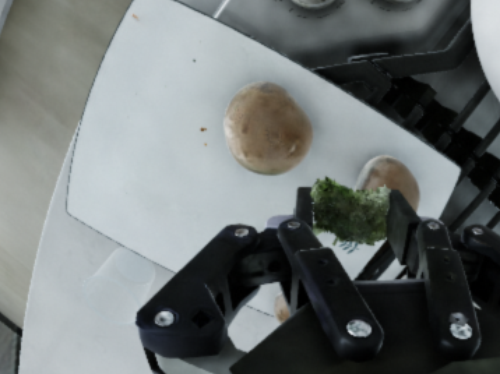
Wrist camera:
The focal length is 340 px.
Any idea how wide the brown mushroom @ [254, 112] is? In cm, please. Number only.
5.9
Find the depth of the brown mushroom @ [254, 112]. In cm, please. Number only.
19.4
ok so the hob grate @ [450, 57] and the small broccoli floret @ [349, 221], which one is further away from the camera in this shot
hob grate
